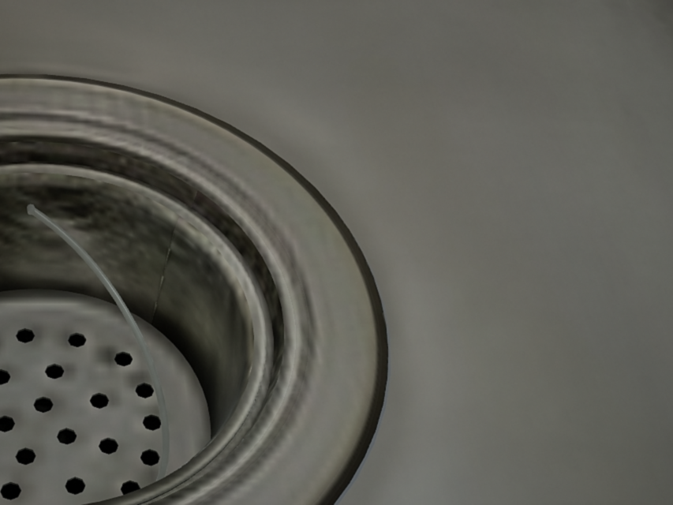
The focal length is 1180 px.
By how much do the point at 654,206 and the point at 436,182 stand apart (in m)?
0.045

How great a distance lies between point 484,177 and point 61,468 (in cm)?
9.7

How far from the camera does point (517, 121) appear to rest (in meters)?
0.246

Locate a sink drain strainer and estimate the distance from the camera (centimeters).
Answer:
[152, 285], 22.7 centimeters

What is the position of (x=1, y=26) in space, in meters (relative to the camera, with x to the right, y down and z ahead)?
(-0.066, -0.044, 0.230)

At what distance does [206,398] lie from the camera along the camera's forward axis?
0.736 feet

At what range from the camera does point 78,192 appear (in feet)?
0.712

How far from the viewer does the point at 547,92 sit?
0.254 meters

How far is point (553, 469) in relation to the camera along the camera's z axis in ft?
0.616

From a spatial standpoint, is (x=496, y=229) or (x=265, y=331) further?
(x=496, y=229)

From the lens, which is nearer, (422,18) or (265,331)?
(265,331)

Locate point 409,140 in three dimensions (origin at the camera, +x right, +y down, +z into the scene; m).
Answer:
(0.015, -0.022, 0.234)

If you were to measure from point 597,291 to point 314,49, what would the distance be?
0.078m

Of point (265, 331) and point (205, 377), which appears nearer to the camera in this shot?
point (265, 331)

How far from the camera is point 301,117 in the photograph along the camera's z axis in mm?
232

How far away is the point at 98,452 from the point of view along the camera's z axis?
0.212 metres

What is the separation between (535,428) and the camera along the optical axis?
0.632ft

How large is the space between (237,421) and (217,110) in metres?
0.068
